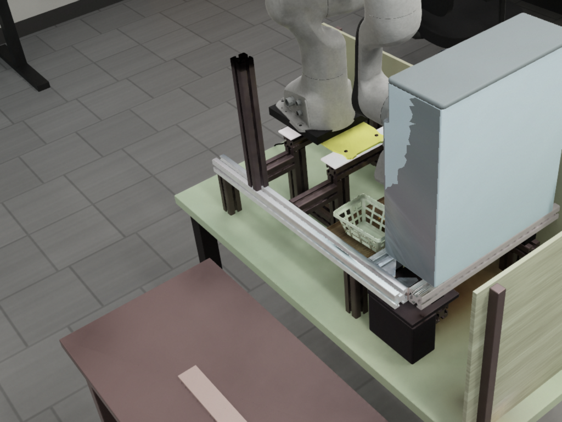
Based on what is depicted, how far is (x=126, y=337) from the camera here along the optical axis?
1.874 meters

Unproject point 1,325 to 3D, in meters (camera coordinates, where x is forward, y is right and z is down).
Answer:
(2.999, -1.039, 0.424)

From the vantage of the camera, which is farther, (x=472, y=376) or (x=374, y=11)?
(x=374, y=11)

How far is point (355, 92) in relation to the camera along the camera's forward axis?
1.774m

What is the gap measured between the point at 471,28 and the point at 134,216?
1658 millimetres

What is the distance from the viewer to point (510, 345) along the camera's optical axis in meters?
1.479

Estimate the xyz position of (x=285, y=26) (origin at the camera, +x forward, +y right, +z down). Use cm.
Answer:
(185.7, 0.9, -42.4)

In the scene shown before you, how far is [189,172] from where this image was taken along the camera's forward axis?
3662 millimetres

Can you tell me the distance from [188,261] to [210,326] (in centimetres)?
132.6

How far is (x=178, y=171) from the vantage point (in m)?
3.676

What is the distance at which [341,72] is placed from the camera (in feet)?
6.383

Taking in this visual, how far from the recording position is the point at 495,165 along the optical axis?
5.232 feet

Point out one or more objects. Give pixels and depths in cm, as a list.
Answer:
- washing machine (498, 82): 147.1 cm
- white plastic basket (363, 236): 182.3 cm

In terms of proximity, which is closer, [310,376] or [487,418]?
[487,418]

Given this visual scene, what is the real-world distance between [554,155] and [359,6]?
556 mm

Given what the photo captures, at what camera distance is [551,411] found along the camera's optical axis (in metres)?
2.486

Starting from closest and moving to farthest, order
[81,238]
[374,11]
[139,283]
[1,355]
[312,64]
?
[374,11] < [312,64] < [1,355] < [139,283] < [81,238]

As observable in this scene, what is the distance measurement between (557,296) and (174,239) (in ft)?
6.665
